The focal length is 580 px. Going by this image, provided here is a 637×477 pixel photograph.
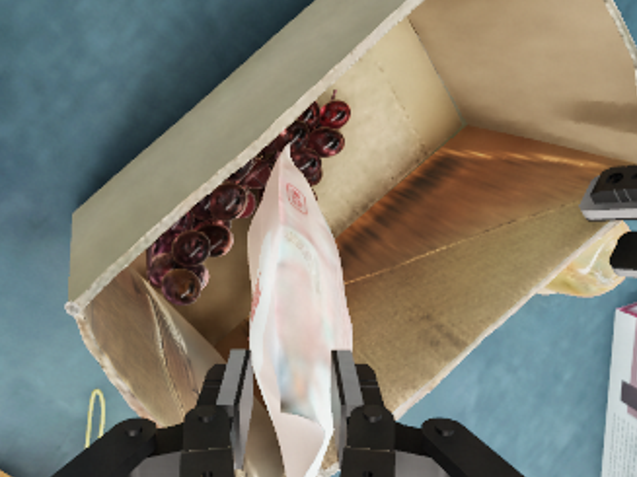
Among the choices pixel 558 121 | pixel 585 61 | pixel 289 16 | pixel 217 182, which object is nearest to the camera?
pixel 217 182

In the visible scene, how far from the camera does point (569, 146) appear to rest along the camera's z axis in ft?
1.034

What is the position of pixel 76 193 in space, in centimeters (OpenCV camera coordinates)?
(-13.7, -2.5, 32.8)

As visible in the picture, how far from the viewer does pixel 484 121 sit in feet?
1.227

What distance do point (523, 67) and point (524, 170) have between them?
2.16 inches

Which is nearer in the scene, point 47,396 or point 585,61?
point 585,61

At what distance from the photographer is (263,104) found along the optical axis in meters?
0.229

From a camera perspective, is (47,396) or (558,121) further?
(47,396)

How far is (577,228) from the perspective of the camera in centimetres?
27.5

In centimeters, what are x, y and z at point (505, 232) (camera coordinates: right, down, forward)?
(9.4, -0.3, 29.9)

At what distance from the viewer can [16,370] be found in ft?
1.118

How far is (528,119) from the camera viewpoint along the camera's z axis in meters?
0.330

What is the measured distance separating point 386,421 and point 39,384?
27.4 centimetres

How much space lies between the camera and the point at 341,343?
25.3 cm

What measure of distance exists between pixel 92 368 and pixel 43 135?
14.4 centimetres

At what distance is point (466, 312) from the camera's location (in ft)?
0.902

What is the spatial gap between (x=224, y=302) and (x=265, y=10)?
17.6 centimetres
